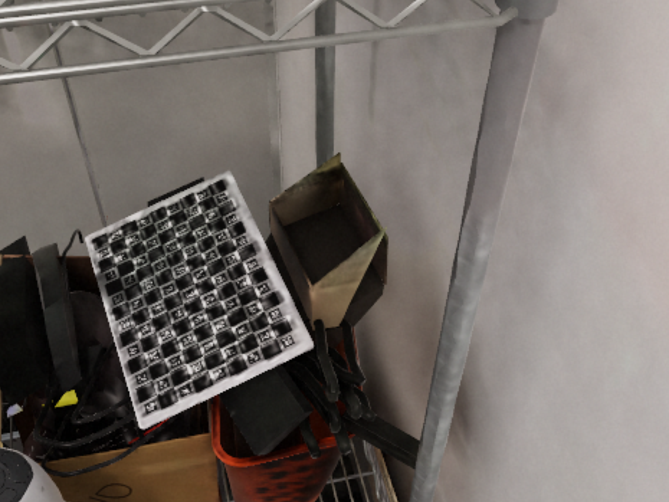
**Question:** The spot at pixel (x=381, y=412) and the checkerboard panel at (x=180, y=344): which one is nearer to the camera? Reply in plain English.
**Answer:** Comparing the spot at pixel (x=381, y=412) with the checkerboard panel at (x=180, y=344), the nearer to the camera is the checkerboard panel at (x=180, y=344).

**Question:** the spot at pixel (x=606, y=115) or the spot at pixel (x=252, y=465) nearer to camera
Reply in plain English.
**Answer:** Of the spot at pixel (x=606, y=115) and the spot at pixel (x=252, y=465), the camera is closer to the spot at pixel (x=606, y=115).

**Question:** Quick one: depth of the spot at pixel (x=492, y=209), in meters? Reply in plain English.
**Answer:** The z-distance from the camera to the spot at pixel (x=492, y=209) is 0.570 meters.

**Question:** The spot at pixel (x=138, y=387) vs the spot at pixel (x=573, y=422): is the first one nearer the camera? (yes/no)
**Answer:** No

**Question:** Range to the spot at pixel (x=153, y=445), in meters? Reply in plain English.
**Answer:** From where the picture was taken, the spot at pixel (x=153, y=445) is about 0.919 meters away.

